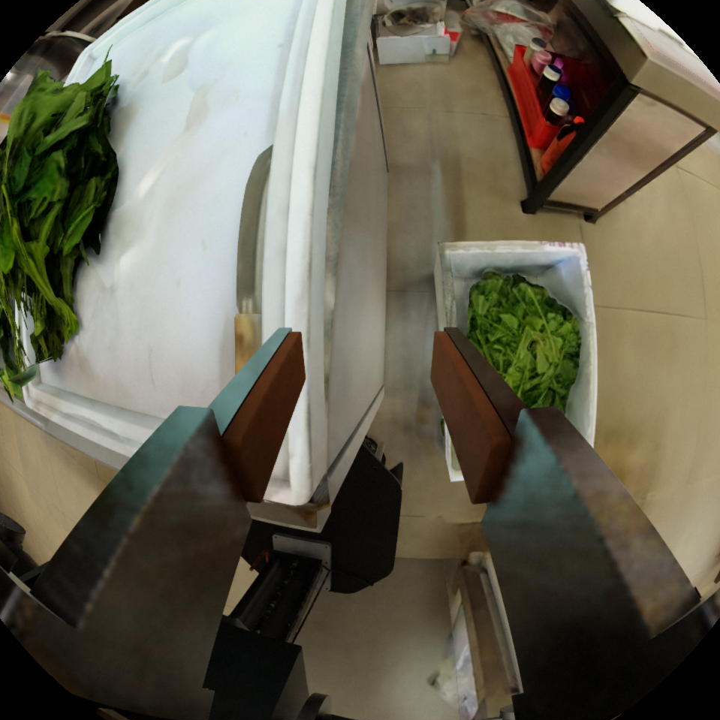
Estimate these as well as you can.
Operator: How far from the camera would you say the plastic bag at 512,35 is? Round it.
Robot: Roughly 63 centimetres.
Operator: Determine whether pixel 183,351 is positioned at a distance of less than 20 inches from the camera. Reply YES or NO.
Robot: YES.
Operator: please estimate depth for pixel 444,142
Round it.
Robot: Roughly 94 centimetres.
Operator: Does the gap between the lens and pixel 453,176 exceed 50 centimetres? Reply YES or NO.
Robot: YES.
